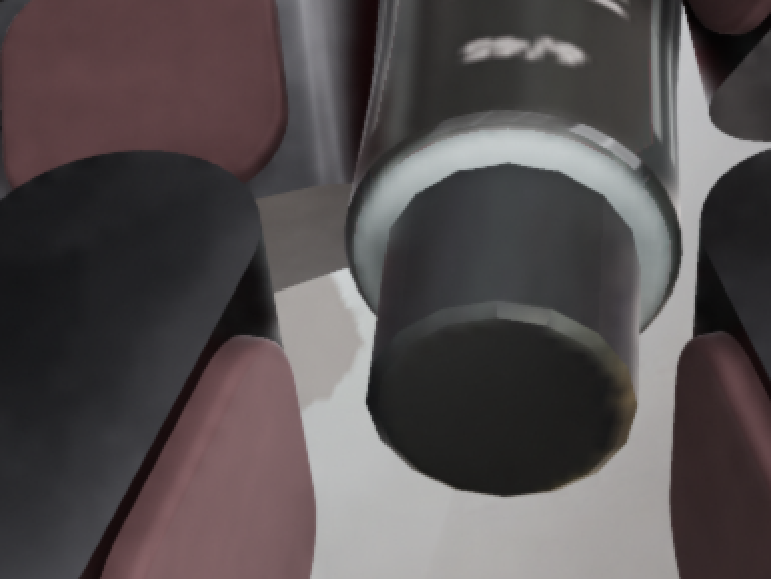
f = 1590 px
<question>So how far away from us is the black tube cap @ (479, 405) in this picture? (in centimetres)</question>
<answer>About 12.5 centimetres from the camera.</answer>
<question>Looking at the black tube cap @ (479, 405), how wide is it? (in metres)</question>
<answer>Close to 0.021 metres.</answer>
